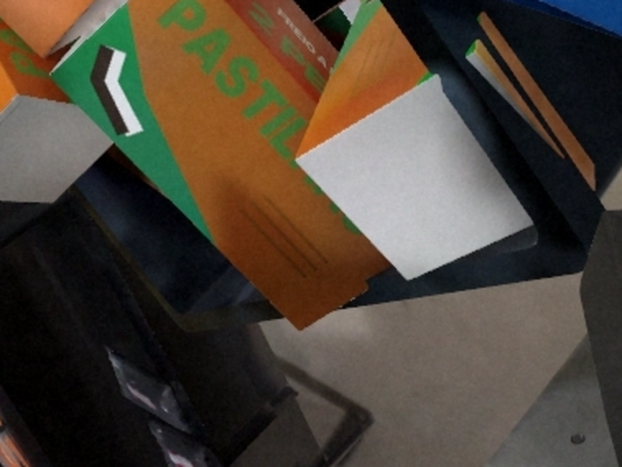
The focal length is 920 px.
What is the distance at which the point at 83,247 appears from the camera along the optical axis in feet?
5.493

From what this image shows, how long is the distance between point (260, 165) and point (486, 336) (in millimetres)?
1558

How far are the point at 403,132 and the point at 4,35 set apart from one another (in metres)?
0.114

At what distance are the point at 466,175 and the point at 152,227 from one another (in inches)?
7.64

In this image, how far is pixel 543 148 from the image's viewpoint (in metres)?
0.196

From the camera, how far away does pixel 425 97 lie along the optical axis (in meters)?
0.196

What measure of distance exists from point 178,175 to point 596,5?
168 millimetres

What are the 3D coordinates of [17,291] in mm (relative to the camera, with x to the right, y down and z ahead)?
(-613, 122, 1891)

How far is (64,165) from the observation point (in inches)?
10.72

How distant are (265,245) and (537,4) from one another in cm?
15.3

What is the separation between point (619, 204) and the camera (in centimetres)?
135.0

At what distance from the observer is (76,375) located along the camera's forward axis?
2.015 meters

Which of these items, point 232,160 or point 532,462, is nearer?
point 232,160

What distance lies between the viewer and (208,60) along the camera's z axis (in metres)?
0.230

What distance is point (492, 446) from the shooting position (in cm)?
197.0

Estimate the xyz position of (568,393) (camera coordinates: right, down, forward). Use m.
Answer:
(0.078, 0.048, 0.291)

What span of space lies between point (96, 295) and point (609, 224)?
5.676ft

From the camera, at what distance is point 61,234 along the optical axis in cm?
171.0

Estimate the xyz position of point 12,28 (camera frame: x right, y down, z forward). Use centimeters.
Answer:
(-8.3, -5.7, 24.6)
